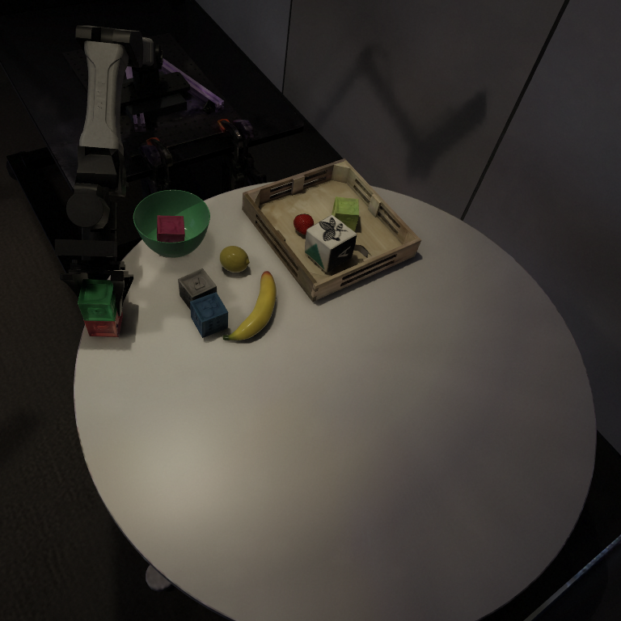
[INFO] the lemon located at (230, 260) → the toy banana located at (262, 318) length: 0.150 metres
[INFO] measured distance the green bowl located at (190, 203) to the green block located at (102, 294): 0.316 metres
[INFO] Distance (pixel (310, 414), pixel (564, 385)): 0.519 metres
[INFO] the green bowl located at (190, 203) depth: 1.213 metres
[INFO] less depth (the green block located at (102, 294) vs the lemon located at (230, 260)): the green block
[INFO] camera-to-pixel (331, 24) distance: 2.297 metres
